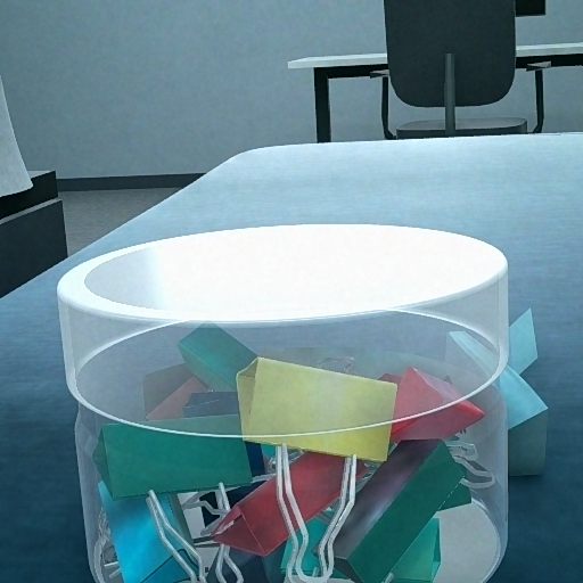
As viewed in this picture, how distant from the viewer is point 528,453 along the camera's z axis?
0.921 feet

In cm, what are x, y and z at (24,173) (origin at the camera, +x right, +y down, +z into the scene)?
(-20.5, -9.0, 81.5)

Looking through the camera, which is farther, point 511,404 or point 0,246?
point 0,246

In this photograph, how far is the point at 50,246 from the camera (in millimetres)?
851

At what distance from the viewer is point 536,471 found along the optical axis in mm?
282

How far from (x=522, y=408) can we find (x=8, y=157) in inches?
23.31

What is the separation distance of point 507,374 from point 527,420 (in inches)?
1.19

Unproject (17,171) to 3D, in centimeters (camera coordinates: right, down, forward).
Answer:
(-20.7, -9.1, 80.2)

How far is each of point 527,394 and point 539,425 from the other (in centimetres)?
1.4

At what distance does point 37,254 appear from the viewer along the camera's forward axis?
0.826m

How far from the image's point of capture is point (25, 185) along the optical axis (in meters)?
0.808

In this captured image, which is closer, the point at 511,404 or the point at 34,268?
the point at 511,404

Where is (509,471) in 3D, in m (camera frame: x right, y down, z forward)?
(0.058, 0.048, 0.281)

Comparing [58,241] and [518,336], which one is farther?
[58,241]

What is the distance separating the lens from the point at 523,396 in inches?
11.44

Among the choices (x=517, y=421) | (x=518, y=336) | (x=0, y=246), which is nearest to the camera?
(x=517, y=421)

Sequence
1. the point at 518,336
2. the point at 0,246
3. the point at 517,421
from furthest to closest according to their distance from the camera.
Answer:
the point at 0,246 → the point at 518,336 → the point at 517,421

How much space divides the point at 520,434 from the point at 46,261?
0.621 meters

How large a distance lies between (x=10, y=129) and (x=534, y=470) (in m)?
0.620

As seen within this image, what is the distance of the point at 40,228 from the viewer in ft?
2.732

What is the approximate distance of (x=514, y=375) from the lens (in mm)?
306

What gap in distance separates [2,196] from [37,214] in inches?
1.59

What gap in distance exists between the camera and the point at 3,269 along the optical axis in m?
0.772
